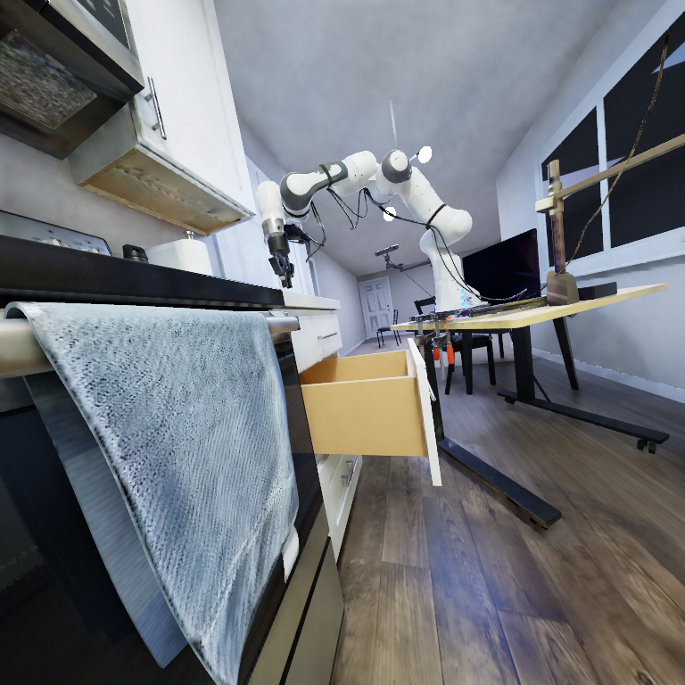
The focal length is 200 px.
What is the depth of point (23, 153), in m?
0.56
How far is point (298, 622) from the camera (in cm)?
38.3
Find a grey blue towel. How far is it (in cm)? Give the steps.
Pixel: (213, 540)
Edge pixels: (131, 305), (241, 654)
Apparent span = √((241 - 131)² + (654 - 305)²) = 366 px
True span ≈ 32.2 cm
Depth = focal length · true span / apparent span = 200 · 32.2 / 366 = 17.6 cm
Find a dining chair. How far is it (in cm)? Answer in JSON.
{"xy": [475, 342], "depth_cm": 182.0}
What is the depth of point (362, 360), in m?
0.89
